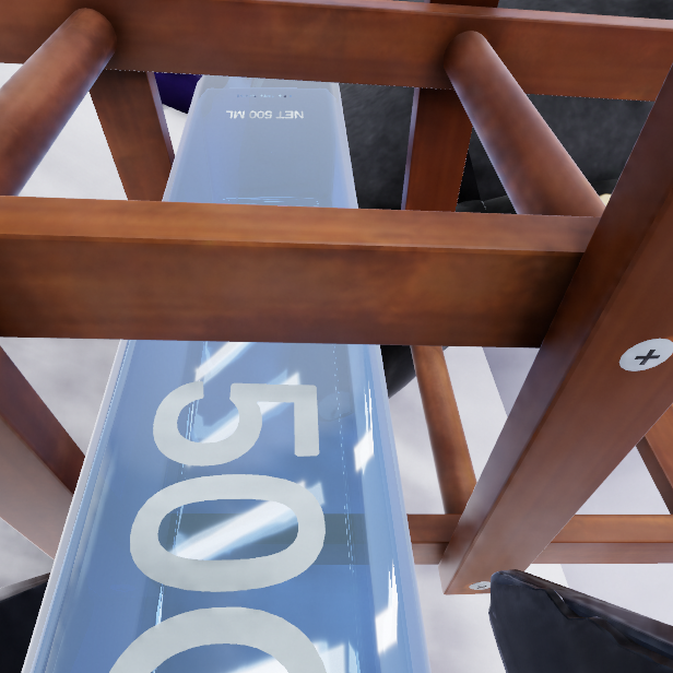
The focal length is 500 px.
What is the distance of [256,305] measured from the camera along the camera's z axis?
71mm

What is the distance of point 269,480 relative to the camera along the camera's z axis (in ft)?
0.285

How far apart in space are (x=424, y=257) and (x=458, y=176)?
0.131 m

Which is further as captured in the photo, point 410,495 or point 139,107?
point 410,495

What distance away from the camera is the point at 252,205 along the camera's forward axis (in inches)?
2.70

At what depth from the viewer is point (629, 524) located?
0.154 metres

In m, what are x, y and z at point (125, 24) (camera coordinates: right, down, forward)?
(-0.057, -0.084, 0.135)

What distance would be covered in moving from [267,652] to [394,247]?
59mm

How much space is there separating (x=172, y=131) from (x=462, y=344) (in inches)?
11.29

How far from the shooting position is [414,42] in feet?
0.469

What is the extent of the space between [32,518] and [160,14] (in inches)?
5.08

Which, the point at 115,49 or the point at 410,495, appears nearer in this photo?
the point at 115,49

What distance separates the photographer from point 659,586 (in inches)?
16.02

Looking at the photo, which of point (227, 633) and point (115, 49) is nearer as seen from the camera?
point (227, 633)

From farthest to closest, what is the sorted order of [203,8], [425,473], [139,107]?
[425,473] > [139,107] > [203,8]

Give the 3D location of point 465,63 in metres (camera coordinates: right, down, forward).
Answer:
(0.033, -0.069, 0.131)

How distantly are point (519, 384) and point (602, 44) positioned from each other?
1.497 feet

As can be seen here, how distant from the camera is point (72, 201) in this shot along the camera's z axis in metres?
0.066

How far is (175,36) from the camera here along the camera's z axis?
5.42 inches

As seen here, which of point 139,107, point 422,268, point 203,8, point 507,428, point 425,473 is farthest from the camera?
point 425,473

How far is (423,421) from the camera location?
37.0 centimetres

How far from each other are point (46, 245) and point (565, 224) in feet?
0.227

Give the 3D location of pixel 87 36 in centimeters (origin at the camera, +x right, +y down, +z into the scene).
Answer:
(-6.1, -7.4, 12.2)
